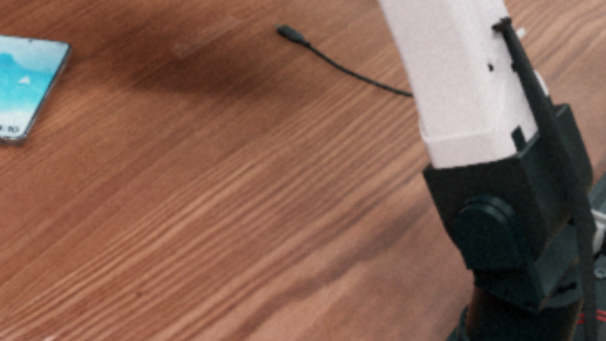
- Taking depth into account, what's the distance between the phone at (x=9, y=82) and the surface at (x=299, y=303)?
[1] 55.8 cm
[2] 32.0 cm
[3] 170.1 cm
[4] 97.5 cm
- [2]
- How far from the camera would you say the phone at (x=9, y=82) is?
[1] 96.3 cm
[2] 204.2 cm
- [1]
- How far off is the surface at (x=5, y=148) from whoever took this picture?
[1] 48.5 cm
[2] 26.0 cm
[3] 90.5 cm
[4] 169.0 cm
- [3]
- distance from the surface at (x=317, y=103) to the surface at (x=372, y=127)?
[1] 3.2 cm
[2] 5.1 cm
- [2]
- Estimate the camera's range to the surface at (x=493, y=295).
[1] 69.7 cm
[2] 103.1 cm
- [1]
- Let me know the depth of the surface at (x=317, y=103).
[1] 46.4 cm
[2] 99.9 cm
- [2]
